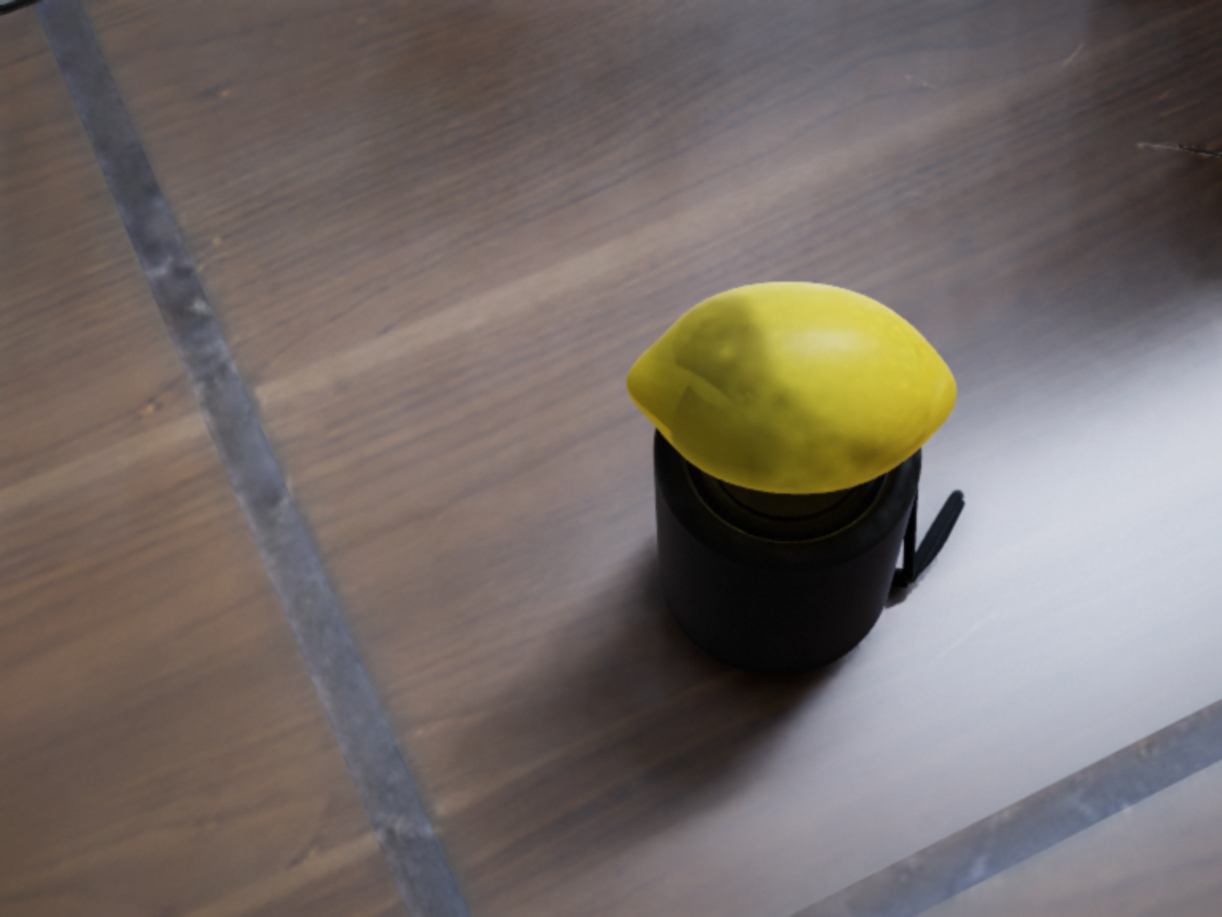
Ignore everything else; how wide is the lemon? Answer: 6.9 centimeters.
